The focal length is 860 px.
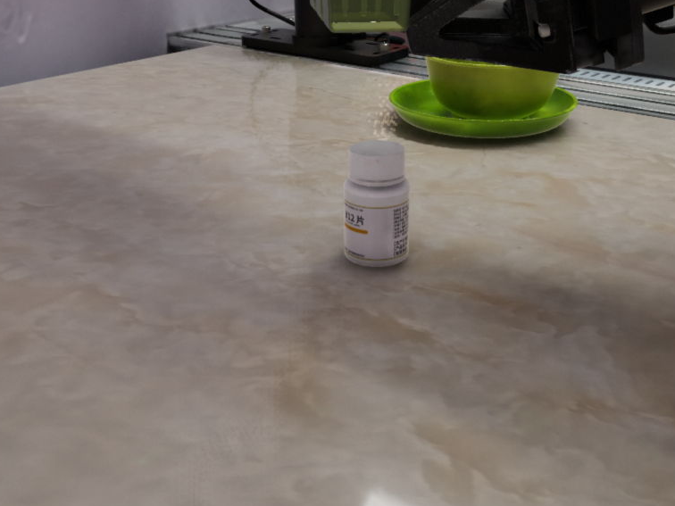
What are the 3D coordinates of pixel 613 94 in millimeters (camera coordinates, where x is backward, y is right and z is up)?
(-780, 253, 146)

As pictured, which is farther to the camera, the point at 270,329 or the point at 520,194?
the point at 520,194

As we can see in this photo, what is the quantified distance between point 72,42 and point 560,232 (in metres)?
0.689

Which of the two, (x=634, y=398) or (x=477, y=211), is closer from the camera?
(x=634, y=398)

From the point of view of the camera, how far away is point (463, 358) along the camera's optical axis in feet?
1.175

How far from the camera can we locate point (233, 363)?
35.7 centimetres

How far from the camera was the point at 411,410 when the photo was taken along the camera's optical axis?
32.3 cm

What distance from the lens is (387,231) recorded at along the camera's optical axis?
17.07 inches

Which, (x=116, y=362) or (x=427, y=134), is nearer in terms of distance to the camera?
(x=116, y=362)

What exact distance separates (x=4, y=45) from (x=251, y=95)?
31.0 cm

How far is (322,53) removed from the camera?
936mm

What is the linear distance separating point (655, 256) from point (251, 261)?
0.214 meters

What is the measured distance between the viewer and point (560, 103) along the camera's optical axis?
28.00 inches

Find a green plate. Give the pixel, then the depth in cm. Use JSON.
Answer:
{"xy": [429, 117], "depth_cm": 64.3}

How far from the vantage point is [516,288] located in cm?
41.7

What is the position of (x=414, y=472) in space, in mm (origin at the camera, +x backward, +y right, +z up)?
(-290, 26, -74)

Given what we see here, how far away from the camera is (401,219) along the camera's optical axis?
436mm

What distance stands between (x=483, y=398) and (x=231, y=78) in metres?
0.593
